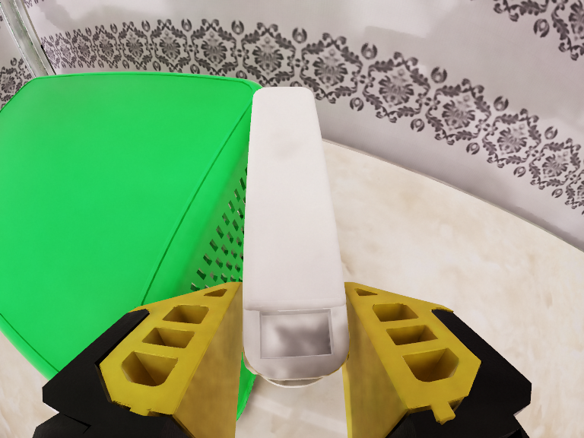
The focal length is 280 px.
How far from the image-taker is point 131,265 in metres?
0.101

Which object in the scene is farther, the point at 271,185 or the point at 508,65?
the point at 508,65

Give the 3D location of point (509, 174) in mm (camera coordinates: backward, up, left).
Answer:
(-223, 45, -220)

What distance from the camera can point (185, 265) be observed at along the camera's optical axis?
107 millimetres

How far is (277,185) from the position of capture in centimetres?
9.0

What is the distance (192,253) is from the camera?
0.111 m

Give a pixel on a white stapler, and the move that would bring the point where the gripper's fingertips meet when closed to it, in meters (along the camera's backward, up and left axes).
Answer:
(293, 353), offset (0.031, -0.009, 0.000)

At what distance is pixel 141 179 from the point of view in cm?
12.2

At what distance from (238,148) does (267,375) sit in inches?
4.17

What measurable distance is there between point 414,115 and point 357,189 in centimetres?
8.7

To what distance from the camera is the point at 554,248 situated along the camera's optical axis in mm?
218

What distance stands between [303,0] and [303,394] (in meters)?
0.288

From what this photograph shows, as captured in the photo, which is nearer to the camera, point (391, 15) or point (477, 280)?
point (391, 15)

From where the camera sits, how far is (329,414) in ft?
0.508

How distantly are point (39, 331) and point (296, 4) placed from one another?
0.878 ft

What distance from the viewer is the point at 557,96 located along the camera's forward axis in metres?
0.140

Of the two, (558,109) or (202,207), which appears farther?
(558,109)

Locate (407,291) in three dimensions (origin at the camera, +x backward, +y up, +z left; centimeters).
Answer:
(-19.9, -5.6, -8.8)
